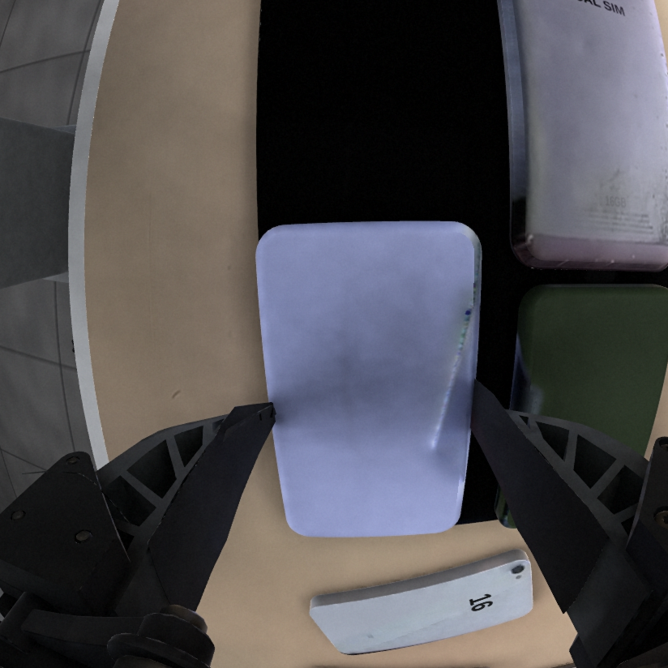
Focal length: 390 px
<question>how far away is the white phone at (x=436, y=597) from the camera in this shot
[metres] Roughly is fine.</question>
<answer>Depth: 0.15 metres.</answer>
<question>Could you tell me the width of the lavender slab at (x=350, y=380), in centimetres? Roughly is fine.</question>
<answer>Approximately 6 centimetres.</answer>
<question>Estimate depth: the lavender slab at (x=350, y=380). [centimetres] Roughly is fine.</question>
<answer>12 centimetres, roughly.</answer>
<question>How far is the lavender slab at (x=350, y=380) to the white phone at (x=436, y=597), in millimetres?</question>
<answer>It's about 129 millimetres.</answer>
